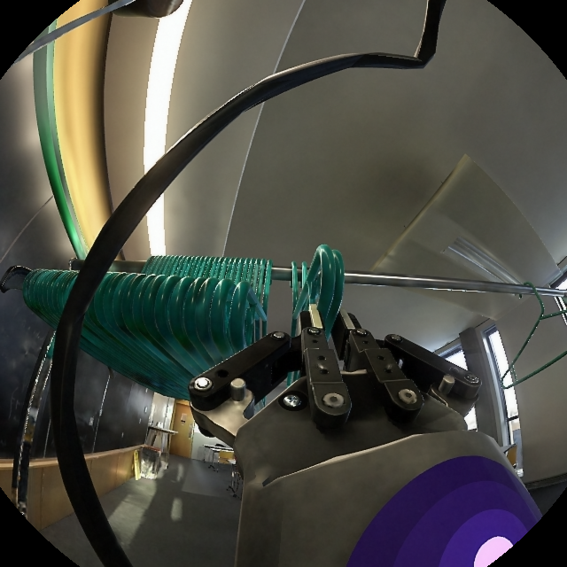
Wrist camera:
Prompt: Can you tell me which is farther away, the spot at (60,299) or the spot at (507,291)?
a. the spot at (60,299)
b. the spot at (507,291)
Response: b. the spot at (507,291)

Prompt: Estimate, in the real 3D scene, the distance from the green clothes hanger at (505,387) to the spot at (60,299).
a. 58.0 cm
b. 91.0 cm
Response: b. 91.0 cm

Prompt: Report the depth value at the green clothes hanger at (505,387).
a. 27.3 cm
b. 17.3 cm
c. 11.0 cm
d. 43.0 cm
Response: d. 43.0 cm

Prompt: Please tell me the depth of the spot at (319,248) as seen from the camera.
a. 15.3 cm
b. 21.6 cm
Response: a. 15.3 cm

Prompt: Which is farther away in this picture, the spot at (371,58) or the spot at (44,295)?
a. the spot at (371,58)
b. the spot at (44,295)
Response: b. the spot at (44,295)

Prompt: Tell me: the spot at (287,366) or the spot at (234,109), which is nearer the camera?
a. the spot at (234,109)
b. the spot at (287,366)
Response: a. the spot at (234,109)

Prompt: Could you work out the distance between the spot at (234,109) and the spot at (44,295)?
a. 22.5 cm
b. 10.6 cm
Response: a. 22.5 cm

